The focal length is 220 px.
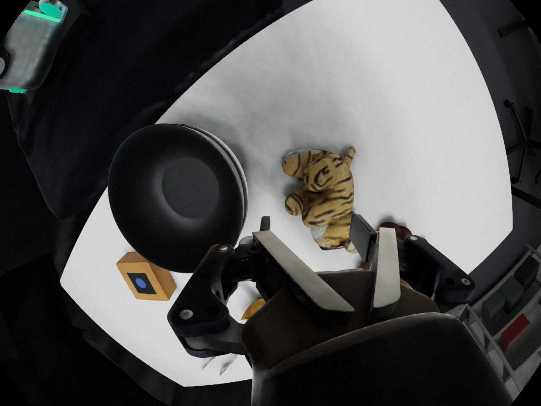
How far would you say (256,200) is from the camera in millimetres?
299

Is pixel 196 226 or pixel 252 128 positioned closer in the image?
pixel 252 128

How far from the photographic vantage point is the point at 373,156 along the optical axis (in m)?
0.266

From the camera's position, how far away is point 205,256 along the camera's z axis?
0.107m

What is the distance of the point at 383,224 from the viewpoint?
0.284 meters

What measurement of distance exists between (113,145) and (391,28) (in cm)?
45.4

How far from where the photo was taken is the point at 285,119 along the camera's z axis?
0.849 ft

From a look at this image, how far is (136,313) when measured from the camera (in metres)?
0.425

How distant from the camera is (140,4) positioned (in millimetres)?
159

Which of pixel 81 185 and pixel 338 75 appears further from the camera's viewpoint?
pixel 81 185

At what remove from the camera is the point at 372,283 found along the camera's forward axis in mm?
86

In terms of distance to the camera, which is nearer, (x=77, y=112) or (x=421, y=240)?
(x=421, y=240)

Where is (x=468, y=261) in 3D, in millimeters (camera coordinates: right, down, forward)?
(431, 126, 318)

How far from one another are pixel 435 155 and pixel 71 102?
56.7 cm

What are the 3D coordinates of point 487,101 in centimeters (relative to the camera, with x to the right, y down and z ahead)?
(38.0, -17.7, 20.9)

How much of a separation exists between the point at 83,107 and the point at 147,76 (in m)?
0.127

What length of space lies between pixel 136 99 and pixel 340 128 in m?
0.271

